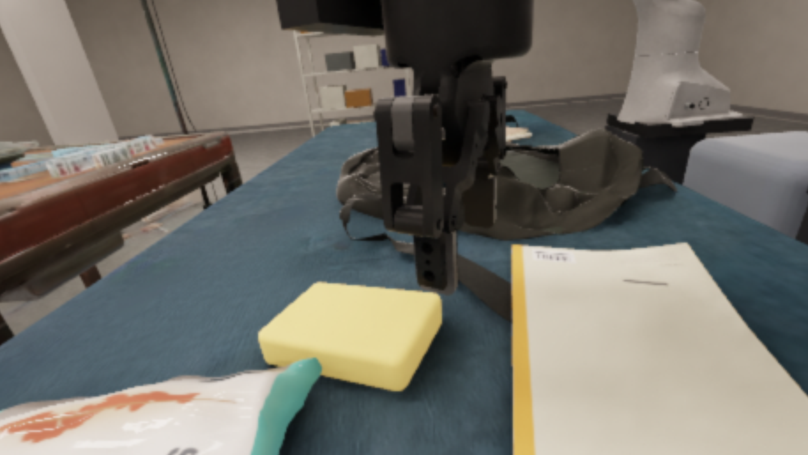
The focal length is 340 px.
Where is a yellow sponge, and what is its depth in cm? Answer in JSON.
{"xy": [395, 340], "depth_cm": 21.4}
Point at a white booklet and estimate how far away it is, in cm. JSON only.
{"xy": [667, 346], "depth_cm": 21.3}
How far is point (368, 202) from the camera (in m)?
0.457
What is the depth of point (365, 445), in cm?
18.2
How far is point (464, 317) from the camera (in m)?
0.265
